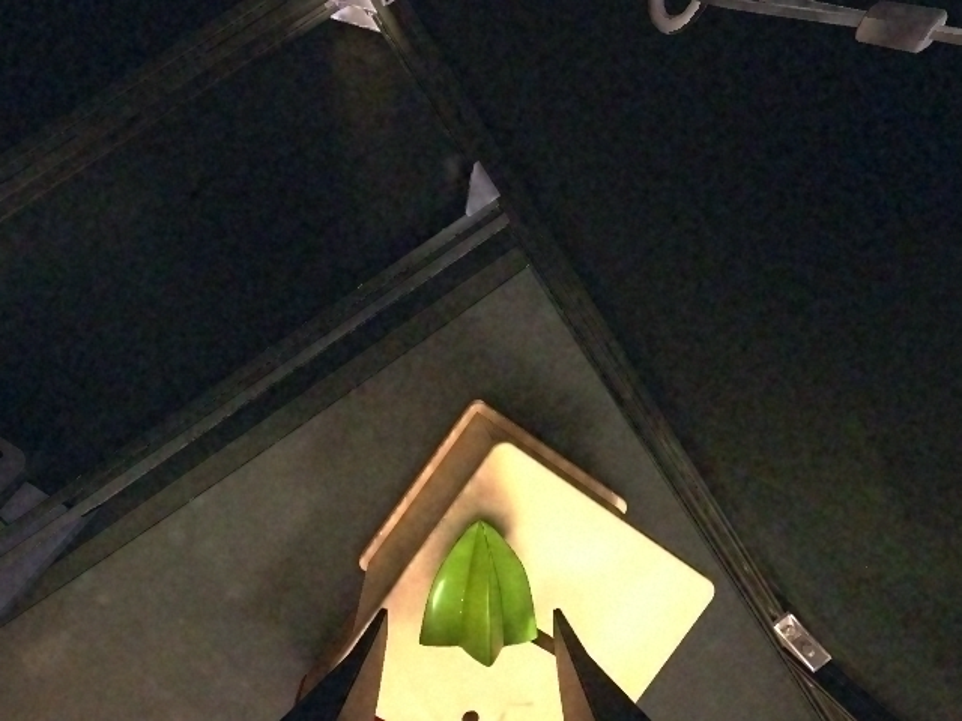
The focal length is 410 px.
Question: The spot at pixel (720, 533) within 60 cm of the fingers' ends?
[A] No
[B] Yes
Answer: [B]

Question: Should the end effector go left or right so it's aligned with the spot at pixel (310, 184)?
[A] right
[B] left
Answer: [B]

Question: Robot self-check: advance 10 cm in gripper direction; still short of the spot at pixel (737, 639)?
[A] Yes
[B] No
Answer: [A]

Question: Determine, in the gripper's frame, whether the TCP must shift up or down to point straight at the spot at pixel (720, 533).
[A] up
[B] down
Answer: [B]

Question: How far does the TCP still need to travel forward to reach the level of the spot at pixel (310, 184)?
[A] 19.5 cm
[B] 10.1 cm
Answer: [B]

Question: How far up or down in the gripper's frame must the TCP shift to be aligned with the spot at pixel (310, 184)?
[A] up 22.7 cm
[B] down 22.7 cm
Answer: [A]

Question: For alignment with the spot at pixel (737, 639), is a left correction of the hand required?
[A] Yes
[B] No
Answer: [B]

